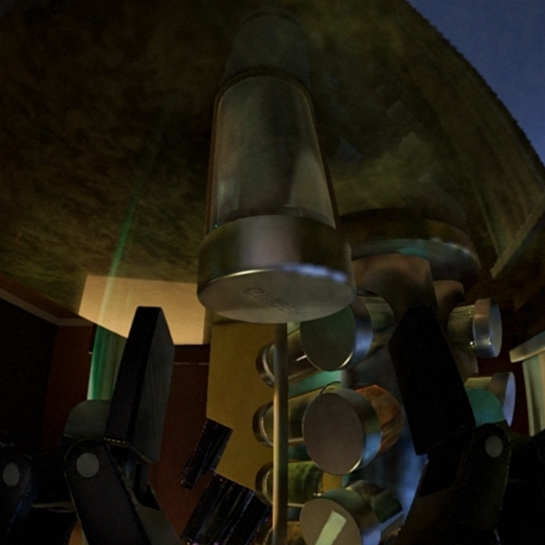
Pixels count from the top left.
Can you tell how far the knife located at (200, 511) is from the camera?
About 30.0 centimeters.
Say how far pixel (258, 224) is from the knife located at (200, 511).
Straight line: 37.8 centimeters.
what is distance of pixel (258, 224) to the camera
Approximately 7.5 centimeters.
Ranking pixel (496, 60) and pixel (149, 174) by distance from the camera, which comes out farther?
Pixel (149, 174) is deeper.
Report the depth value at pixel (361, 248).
Maybe 18.5 centimeters.
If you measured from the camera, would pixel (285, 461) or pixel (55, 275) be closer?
It's pixel (285, 461).
